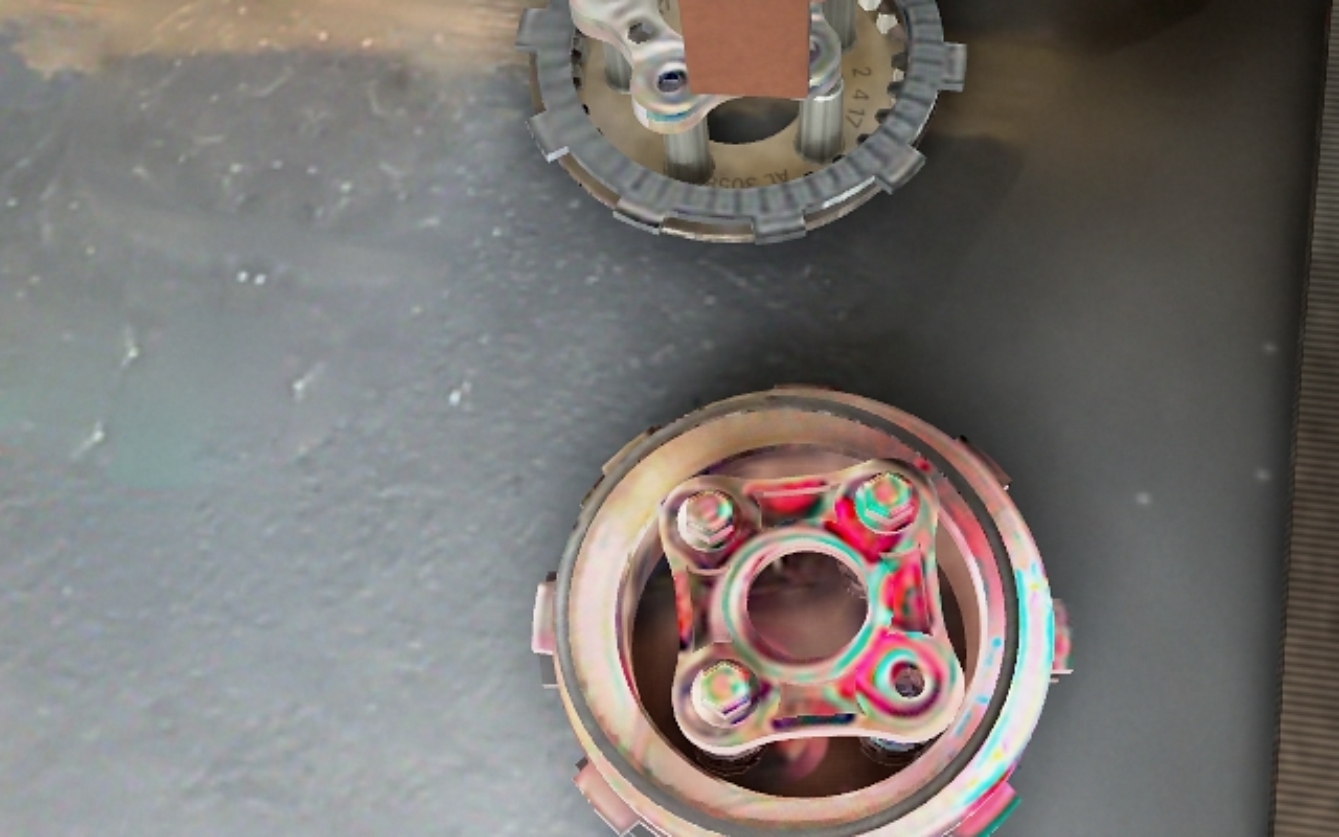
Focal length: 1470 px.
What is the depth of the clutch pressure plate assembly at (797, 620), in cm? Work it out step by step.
True size ≈ 9.2 cm
Edges: (569, 620), (1003, 620)
Size in the image = 1003 − 569 = 434 px
Distance from the camera = focal length × true size ÷ size in the image = 1470 × 9.2 ÷ 434 = 31.2 cm
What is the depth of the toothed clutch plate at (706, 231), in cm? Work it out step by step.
True size ≈ 2.3 cm
Edges: (665, 225), (753, 233)
Size in the image = √((753 − 665)² + (233 − 225)²) = 88 px
Distance from the camera = focal length × true size ÷ size in the image = 1470 × 2.3 ÷ 88 = 38.4 cm
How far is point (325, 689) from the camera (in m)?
0.346
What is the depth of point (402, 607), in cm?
35.3
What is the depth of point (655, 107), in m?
0.361
